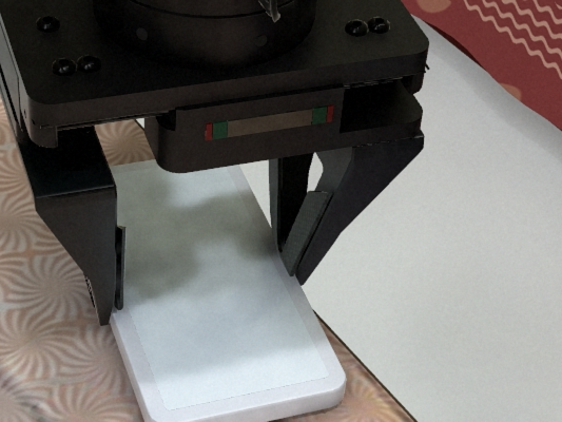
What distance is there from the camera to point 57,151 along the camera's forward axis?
13.67 inches

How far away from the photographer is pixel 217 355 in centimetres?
38.7

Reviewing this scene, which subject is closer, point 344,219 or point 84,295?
point 344,219

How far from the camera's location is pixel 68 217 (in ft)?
1.124

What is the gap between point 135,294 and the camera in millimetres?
403

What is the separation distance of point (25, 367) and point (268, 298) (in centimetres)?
7.3

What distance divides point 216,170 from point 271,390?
0.317 ft

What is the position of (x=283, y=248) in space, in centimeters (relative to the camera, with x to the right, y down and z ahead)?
(0.1, 1.1, 42.4)

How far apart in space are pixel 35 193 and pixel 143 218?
0.096 metres

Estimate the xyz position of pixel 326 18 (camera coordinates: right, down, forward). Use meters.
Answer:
(0.012, -0.049, 0.354)

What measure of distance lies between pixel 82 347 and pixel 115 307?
0.015 m

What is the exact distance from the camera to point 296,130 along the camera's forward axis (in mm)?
346

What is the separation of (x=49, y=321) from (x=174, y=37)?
0.115 metres

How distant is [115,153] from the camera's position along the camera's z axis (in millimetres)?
467

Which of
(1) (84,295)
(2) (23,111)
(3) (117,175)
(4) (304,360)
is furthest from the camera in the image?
(3) (117,175)

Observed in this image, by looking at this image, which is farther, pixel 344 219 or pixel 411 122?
pixel 344 219

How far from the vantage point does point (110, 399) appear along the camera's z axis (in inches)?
15.11

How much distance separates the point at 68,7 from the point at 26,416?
112 millimetres

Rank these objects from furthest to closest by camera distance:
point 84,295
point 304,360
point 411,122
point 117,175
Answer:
point 117,175, point 84,295, point 304,360, point 411,122

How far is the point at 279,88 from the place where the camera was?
1.106ft

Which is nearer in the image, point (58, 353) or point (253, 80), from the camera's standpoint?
point (253, 80)

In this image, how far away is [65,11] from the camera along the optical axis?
348mm

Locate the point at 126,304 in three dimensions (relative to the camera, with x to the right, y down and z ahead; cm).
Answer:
(-4.5, 2.7, 40.0)
